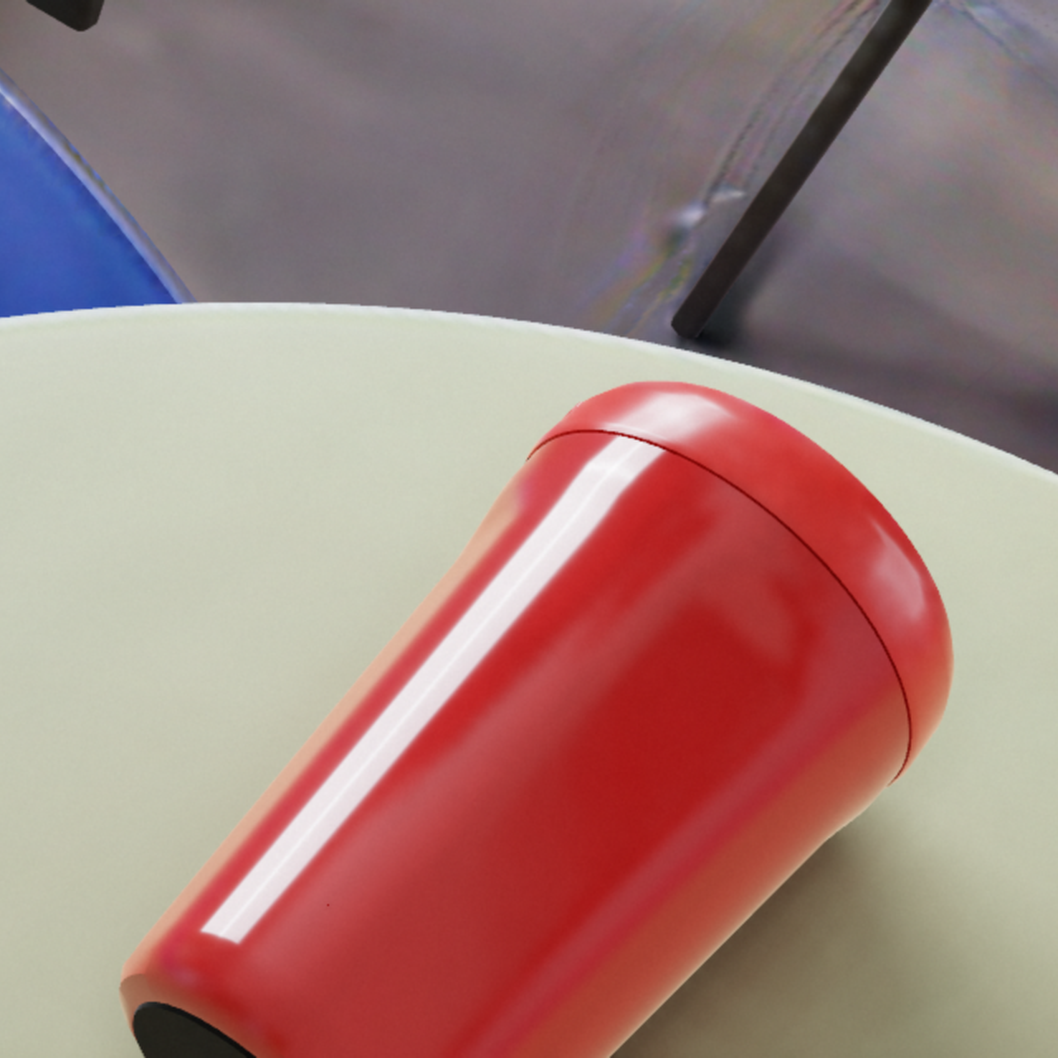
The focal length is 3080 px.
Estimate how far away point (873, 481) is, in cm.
63.4
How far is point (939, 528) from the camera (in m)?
0.626
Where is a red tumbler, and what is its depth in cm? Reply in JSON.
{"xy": [450, 903], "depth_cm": 47.6}
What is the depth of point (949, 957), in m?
0.554
